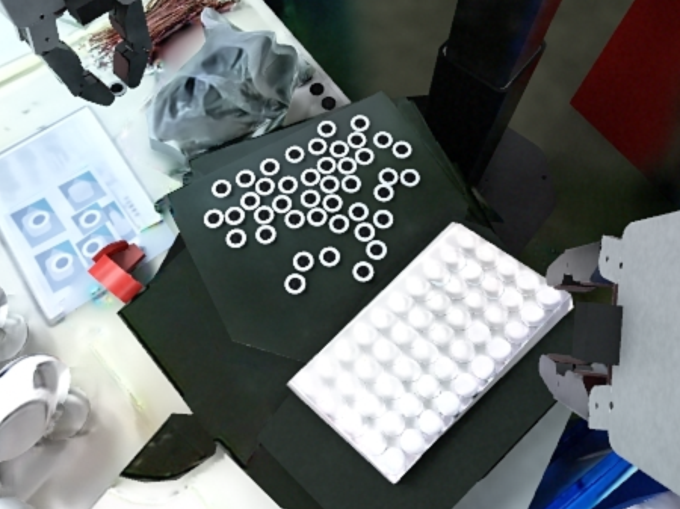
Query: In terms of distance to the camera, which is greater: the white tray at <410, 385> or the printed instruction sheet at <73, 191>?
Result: The printed instruction sheet
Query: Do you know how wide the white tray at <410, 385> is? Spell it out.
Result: Sixteen centimetres
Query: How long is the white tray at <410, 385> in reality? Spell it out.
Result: Thirty centimetres
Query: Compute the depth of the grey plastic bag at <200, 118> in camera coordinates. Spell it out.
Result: Eighty centimetres
